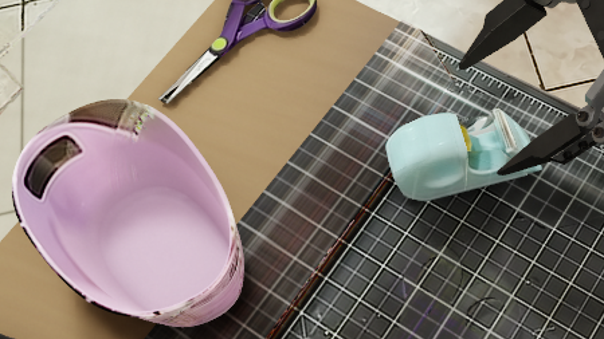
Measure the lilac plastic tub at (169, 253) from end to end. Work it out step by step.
Real size ≈ 15.0 cm
Edges: (61, 116), (200, 324)
Apparent size = √((200 − 61)² + (324 − 116)²) = 250 px
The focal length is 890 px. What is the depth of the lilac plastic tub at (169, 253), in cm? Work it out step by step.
Depth = focal length × real size / apparent size = 890 × 15.0 / 250 = 53.4 cm
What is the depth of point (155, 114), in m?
0.519
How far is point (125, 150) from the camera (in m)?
0.554
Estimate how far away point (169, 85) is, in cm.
62.1
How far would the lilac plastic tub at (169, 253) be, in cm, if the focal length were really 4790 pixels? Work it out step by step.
Depth = focal length × real size / apparent size = 4790 × 15.0 / 250 = 287.4 cm
